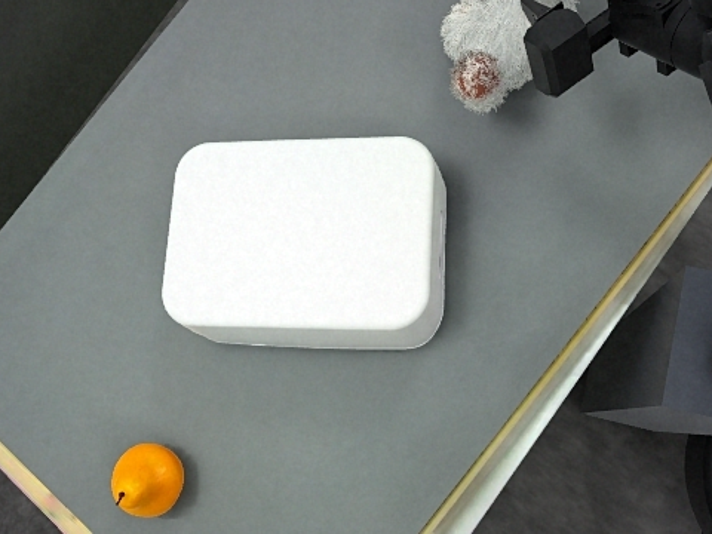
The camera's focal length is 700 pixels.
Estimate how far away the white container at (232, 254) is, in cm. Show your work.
True size: about 27.7 cm
Opposite edges: (167, 242), (445, 242)
Size in the image = 445 - 167 = 278 px
Depth = focal length * true size / size in the image = 700 * 27.7 / 278 = 69.7 cm
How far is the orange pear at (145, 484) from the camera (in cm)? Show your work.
True size: about 6.9 cm
Opposite edges: (138, 515), (156, 445)
Size in the image = sqrt((156 - 138)^2 + (515 - 445)^2) = 72 px
Depth = focal length * true size / size in the image = 700 * 6.9 / 72 = 67.1 cm
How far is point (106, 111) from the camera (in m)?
0.871
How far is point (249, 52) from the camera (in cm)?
84.7
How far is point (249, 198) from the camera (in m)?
0.704
